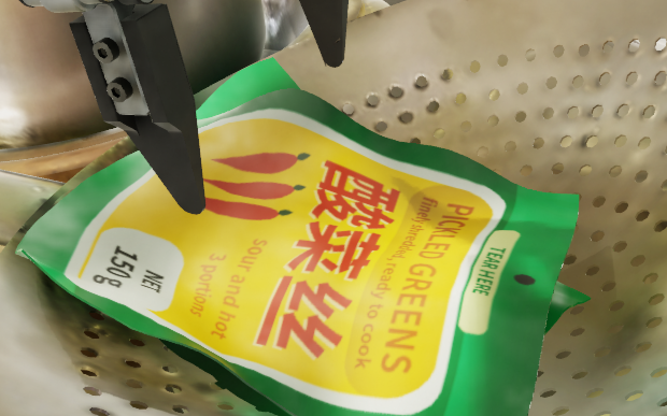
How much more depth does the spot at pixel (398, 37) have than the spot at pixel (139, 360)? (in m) around 0.116 metres
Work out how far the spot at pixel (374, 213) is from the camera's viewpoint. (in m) around 0.300 metres
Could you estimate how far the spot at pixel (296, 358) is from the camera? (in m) around 0.252 metres
